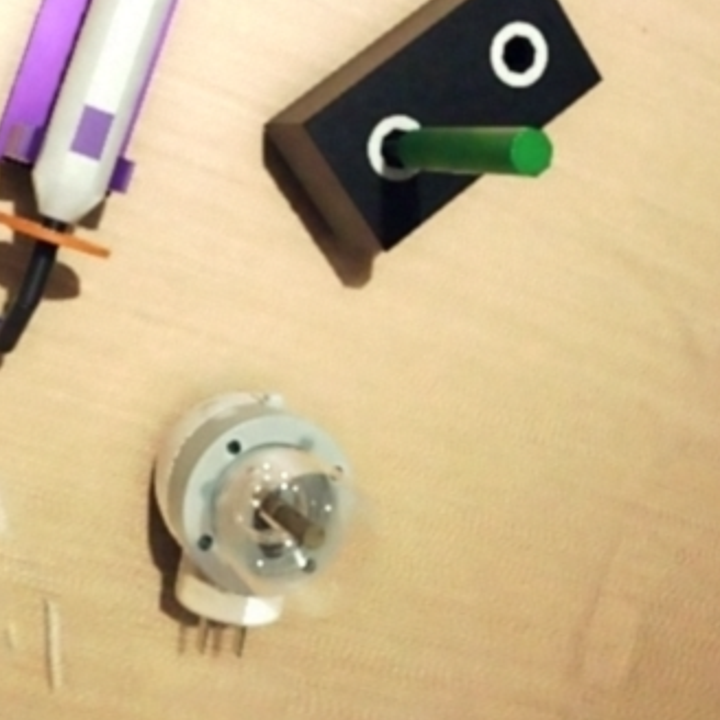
How do point [620, 376] and the rack near [484, 36] compare, which is closer to the camera? Answer: The rack near [484, 36].
Looking at this photo, what's the depth of point [409, 211] (millimeters)? Answer: 365 millimeters.
What's the depth of point [181, 672] in this frame (millimeters)? Answer: 405 millimeters.
how far apart the rack near [484, 36] and point [556, 367]
Use millimeters. Answer: 136 millimeters.
